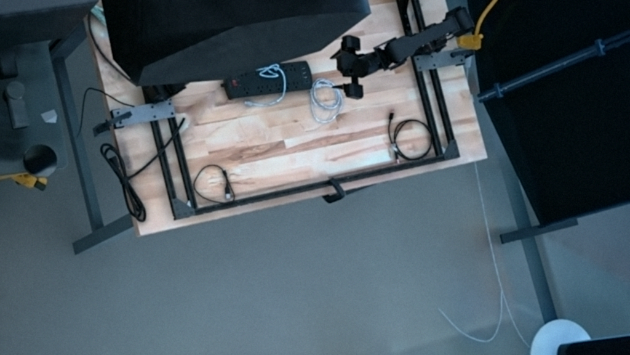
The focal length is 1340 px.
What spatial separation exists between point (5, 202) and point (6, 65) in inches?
42.01

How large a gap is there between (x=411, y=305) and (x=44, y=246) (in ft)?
4.691

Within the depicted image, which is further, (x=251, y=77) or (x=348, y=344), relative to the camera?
(x=348, y=344)

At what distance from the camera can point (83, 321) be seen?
460.8 centimetres

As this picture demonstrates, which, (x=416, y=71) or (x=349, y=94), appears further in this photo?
(x=416, y=71)

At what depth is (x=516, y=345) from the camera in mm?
5305

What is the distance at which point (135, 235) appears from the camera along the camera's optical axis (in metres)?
4.738

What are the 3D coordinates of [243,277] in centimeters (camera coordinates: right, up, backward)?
(-26.1, -36.2, -487.9)

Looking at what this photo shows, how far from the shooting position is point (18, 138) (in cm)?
362.5

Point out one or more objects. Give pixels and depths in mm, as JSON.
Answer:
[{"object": "thin black cable", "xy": [227, 192], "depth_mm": 3988}, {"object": "black coiled cable", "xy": [427, 151], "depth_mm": 4282}]

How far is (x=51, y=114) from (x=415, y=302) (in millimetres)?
2040

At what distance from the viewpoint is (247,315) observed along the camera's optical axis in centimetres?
485.9

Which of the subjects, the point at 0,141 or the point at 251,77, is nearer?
the point at 0,141

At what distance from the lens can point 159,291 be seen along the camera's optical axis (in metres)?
4.738

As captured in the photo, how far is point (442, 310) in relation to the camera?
5195mm

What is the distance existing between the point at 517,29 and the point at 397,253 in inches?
38.36

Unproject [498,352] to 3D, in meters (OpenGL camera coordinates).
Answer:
(0.719, -0.688, -5.264)

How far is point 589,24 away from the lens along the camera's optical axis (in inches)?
184.79
